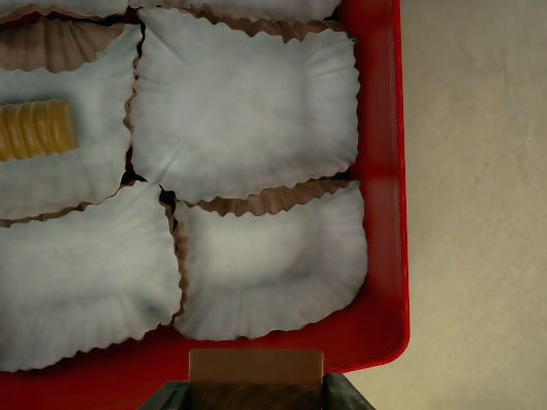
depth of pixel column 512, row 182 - 257 millimetres
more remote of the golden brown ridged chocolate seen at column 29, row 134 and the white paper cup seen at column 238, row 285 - the white paper cup
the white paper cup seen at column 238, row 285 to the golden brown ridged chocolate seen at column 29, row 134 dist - 107 millimetres
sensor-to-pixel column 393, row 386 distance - 280 millimetres
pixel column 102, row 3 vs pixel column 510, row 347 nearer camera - pixel column 102, row 3
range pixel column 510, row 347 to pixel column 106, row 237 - 217 millimetres
